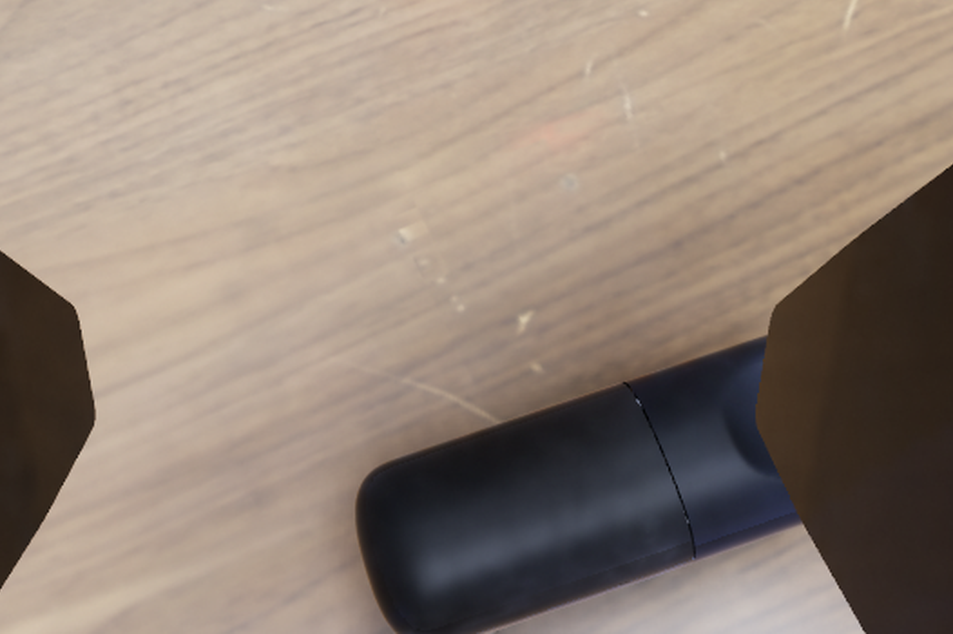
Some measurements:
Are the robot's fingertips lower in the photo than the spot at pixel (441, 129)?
yes
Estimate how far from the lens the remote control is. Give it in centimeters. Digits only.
23
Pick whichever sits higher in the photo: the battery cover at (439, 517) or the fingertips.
the fingertips
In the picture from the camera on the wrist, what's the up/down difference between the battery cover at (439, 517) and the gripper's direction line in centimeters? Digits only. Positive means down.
+9
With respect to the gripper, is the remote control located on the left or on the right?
right
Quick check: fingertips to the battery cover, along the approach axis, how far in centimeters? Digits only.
9
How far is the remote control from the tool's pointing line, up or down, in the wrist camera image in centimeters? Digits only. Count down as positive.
+7
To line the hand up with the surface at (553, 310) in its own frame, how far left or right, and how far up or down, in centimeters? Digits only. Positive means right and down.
+3, +7
